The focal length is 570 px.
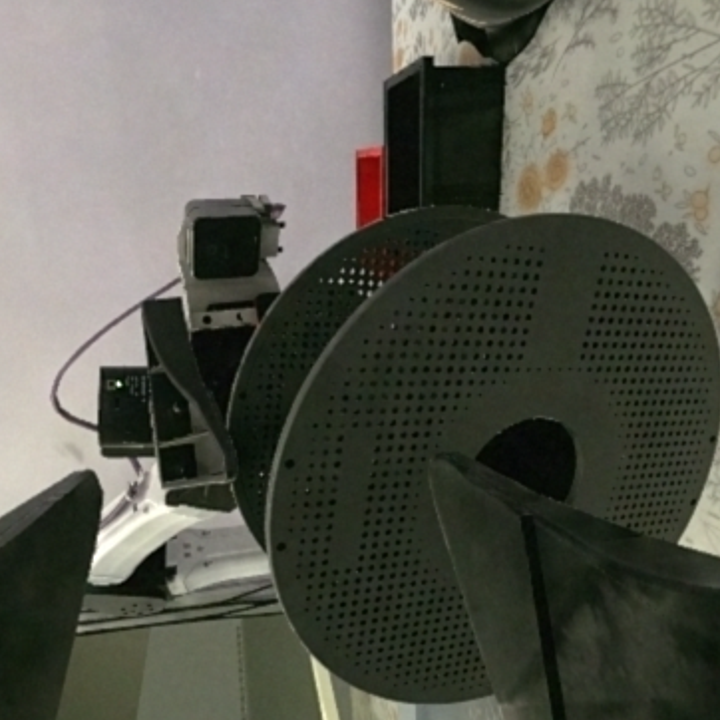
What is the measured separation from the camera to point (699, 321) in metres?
0.240

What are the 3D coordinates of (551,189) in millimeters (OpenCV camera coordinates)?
(147, -134, 473)

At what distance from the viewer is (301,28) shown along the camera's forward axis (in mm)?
822

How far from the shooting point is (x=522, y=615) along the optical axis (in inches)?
4.13

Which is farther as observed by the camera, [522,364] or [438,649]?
[438,649]

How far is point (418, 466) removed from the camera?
0.203 m

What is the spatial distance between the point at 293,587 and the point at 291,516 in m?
0.028

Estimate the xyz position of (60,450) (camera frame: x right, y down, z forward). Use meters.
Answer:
(-0.492, 0.147, 0.885)

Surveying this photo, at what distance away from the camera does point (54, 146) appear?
0.775 meters

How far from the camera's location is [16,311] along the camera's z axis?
816 millimetres

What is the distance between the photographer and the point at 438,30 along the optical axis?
0.652 metres

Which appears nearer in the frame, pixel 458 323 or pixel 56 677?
pixel 56 677

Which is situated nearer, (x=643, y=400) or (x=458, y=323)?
(x=458, y=323)

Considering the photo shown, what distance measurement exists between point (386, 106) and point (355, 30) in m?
0.329

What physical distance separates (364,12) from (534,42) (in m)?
0.461

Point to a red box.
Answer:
[372, 164]

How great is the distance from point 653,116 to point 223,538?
53.8 cm

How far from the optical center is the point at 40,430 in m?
0.869
